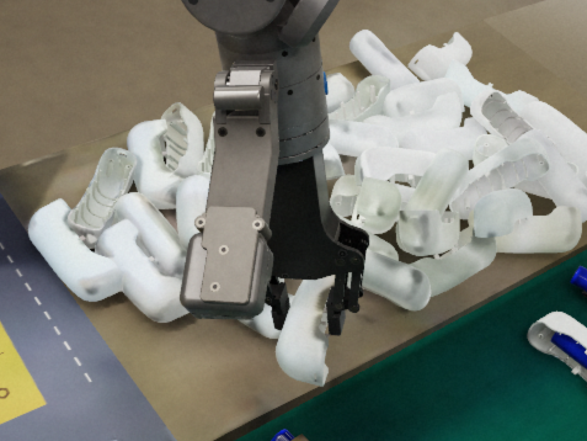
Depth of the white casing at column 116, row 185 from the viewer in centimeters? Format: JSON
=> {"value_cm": 76.4}
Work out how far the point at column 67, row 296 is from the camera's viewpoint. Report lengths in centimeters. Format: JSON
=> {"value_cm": 67.6}
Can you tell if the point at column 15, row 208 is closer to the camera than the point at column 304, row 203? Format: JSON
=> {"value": false}
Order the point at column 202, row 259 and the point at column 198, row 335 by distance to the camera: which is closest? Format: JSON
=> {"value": "point at column 202, row 259"}
